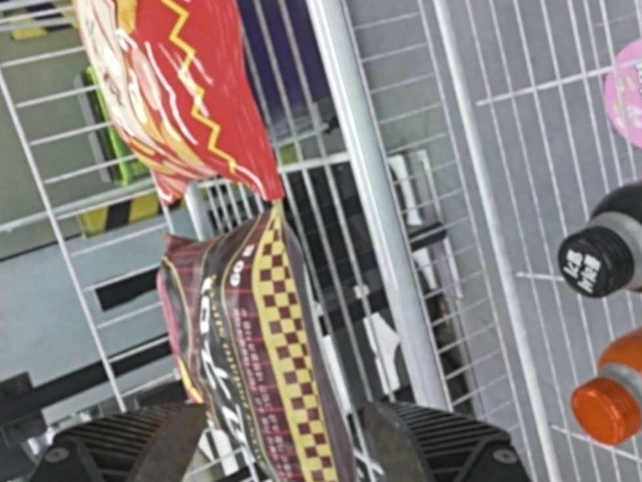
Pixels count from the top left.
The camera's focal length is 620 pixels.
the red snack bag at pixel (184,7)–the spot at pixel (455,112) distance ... 130 centimeters
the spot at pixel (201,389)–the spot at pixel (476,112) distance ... 120 centimeters
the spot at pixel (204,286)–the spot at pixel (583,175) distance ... 107 centimeters
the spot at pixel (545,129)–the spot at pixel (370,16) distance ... 60 centimeters
